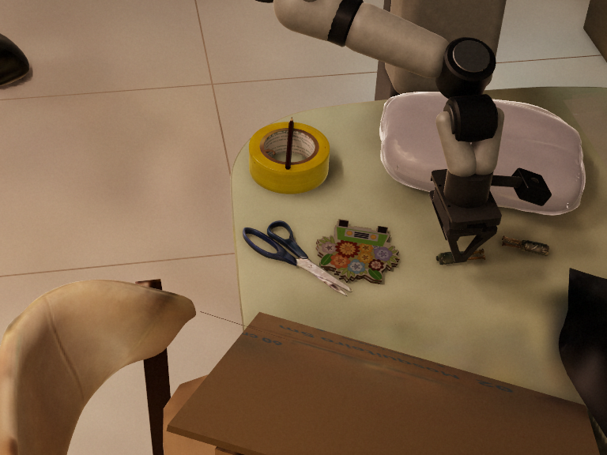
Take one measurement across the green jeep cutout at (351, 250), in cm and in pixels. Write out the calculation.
Actual size ≈ 11.4 cm
Opposite edges: (317, 244), (399, 259)
Size in the image = √((399 − 317)² + (259 − 244)²) = 83 px
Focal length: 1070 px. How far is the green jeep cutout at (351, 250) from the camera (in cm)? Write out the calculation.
Distance = focal length × actual size / size in the image = 1070 × 11.4 / 83 = 147.0 cm
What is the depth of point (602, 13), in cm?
316.0
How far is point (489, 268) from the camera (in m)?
1.448
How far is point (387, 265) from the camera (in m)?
1.438
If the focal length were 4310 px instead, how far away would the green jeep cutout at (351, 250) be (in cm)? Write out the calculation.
Distance = focal length × actual size / size in the image = 4310 × 11.4 / 83 = 592.0 cm
